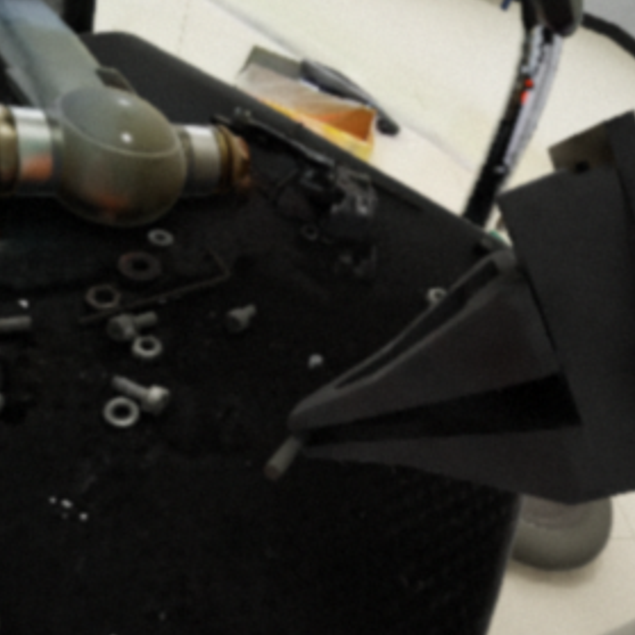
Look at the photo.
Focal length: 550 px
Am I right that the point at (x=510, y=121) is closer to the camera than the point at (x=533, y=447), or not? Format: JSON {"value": false}
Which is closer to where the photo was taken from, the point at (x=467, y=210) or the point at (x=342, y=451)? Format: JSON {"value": "point at (x=342, y=451)"}
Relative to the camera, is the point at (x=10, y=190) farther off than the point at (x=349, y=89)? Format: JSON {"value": false}
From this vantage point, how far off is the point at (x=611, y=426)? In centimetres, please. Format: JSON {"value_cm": 11.6}
